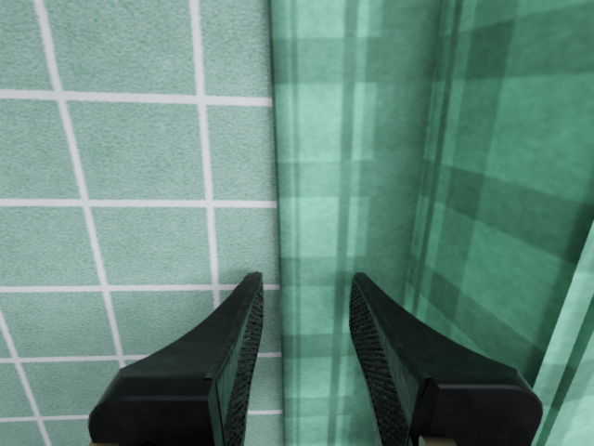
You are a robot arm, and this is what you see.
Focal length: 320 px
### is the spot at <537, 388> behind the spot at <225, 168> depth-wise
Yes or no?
No

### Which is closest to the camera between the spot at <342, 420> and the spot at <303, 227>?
The spot at <303, 227>

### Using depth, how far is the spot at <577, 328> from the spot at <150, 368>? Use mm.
97 millimeters

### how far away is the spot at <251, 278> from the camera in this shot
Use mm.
121 millimeters

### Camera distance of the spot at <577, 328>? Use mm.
76 millimeters

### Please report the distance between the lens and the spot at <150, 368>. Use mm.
67 millimeters

